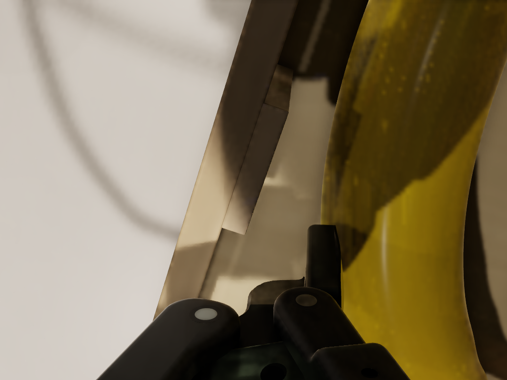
range to the surface at (72, 328) from gripper tips: 0.12 m
the surface at (236, 2) left-right relation to gripper: left
estimated depth of the surface at (236, 2): 0.18 m
gripper-frame vertical shift to the surface at (236, 2): 0.06 m up
